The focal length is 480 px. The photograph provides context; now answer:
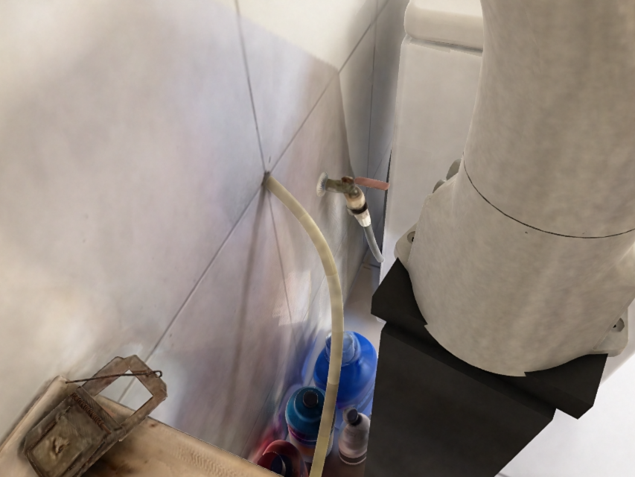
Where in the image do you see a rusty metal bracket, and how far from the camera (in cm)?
[59,447], 33.2 cm

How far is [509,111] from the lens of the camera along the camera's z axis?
0.22 m

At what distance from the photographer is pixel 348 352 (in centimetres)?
102.3

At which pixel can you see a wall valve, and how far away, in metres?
(344,187), 0.847 metres

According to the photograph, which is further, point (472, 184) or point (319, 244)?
point (319, 244)

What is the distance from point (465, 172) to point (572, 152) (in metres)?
0.08

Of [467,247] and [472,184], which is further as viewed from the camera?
[467,247]

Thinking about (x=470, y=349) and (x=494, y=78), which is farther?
(x=470, y=349)

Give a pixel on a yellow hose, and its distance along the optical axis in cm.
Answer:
[272,184], 63.9 cm

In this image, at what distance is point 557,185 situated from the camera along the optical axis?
0.23m

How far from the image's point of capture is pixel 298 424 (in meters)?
0.96

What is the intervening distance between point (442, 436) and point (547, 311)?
24.3 centimetres

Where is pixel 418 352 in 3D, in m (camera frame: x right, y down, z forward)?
(0.083, 0.093, 0.389)

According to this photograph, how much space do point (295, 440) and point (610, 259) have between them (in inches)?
35.70

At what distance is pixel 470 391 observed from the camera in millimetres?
387

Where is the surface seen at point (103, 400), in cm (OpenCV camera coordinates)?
(-16.1, 12.2, 35.7)

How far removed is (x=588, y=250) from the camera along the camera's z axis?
25.5cm

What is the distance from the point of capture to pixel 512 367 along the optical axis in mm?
341

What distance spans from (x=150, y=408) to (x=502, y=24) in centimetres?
33.0

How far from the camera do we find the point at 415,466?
1.982 ft
